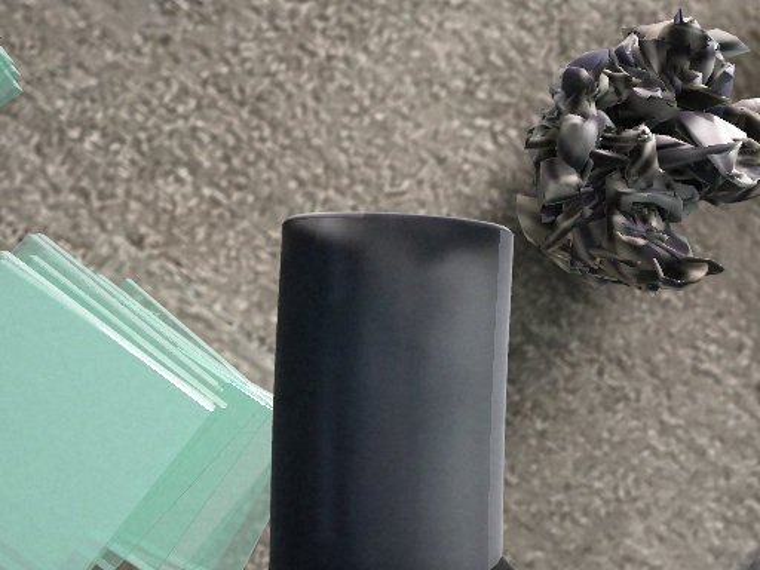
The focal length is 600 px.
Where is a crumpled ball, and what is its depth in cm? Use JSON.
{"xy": [619, 162], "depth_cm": 18.6}
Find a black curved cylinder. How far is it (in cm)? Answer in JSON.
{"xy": [419, 490], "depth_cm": 8.2}
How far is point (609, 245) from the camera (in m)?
0.188
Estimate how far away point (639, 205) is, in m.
0.186
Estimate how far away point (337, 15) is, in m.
0.221
